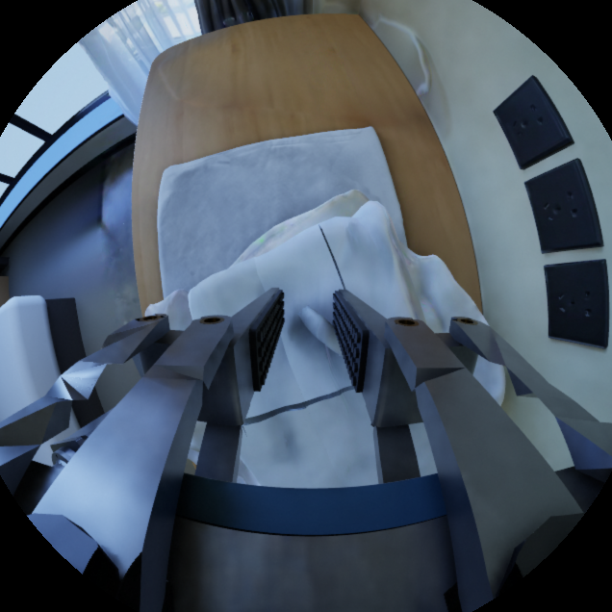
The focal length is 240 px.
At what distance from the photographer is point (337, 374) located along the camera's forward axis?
0.134m

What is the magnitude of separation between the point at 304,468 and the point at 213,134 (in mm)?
461

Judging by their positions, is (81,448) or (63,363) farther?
(63,363)

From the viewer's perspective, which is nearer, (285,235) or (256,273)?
(256,273)

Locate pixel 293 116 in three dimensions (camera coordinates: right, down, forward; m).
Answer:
(-0.021, -0.309, 0.308)

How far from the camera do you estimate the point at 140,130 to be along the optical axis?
0.305 meters

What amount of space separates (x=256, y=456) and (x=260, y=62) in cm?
61.5

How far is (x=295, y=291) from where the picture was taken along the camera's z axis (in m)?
0.141

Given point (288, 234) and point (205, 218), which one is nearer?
point (288, 234)

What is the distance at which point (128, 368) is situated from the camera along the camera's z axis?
44.03 inches

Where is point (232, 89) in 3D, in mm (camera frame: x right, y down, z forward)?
(-136, -403, 302)

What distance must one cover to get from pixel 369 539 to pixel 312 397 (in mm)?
130

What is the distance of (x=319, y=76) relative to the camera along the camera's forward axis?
0.985ft

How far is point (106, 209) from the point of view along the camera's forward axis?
3.467ft

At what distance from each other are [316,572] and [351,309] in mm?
83

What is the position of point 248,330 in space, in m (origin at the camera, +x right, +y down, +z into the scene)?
(-0.016, 0.007, 0.064)

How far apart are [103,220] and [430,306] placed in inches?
67.50

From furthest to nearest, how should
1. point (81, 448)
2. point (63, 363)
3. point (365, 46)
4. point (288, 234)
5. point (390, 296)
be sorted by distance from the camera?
point (63, 363)
point (365, 46)
point (288, 234)
point (390, 296)
point (81, 448)

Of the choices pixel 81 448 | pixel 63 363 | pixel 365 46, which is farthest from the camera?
pixel 63 363

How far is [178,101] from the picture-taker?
11.89 inches

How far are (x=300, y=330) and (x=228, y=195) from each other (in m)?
0.264

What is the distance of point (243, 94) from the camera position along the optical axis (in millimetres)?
303

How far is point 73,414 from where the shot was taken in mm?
853
